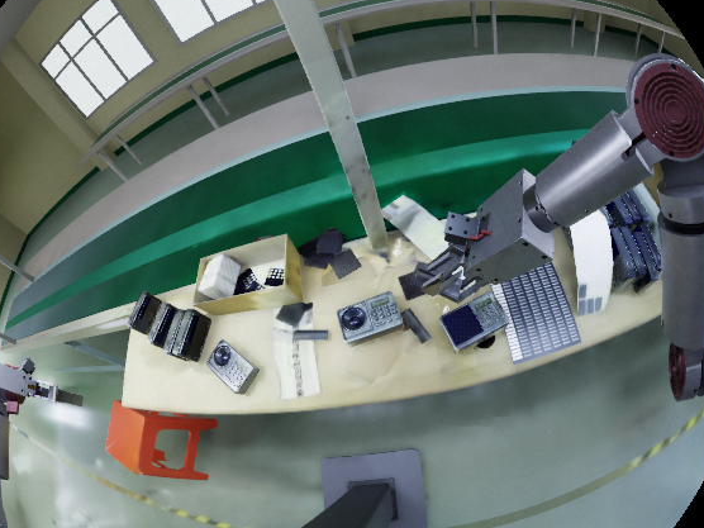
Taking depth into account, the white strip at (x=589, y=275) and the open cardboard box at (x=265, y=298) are 63.3 centimetres apart.
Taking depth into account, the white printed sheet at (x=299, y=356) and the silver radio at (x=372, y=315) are 16.3 centimetres apart.
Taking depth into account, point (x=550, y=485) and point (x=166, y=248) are 172.9 centimetres apart.
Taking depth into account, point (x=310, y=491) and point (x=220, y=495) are 50.8 centimetres apart.
